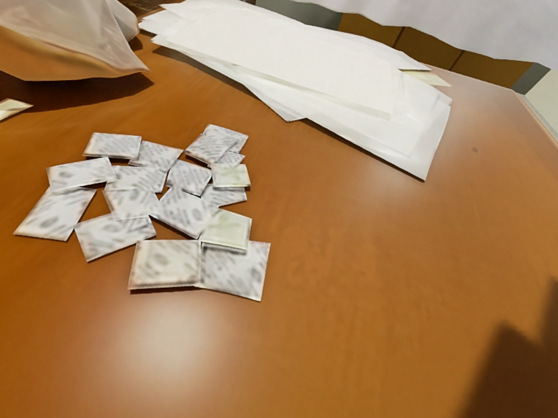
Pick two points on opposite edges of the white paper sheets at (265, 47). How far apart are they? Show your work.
Real size ~ 28.8 cm
Edge pixels: (192, 23), (392, 89)
Size in the image = sqrt((392 - 192)**2 + (89 - 23)**2) = 211 px
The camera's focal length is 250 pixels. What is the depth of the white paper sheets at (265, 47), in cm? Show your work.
Depth = focal length * real size / size in the image = 250 * 28.8 / 211 = 34.1 cm
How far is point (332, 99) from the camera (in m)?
0.298
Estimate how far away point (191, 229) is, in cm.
15.9
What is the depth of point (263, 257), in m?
0.158
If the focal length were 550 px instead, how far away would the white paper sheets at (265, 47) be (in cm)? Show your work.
Depth = focal length * real size / size in the image = 550 * 28.8 / 211 = 75.1 cm
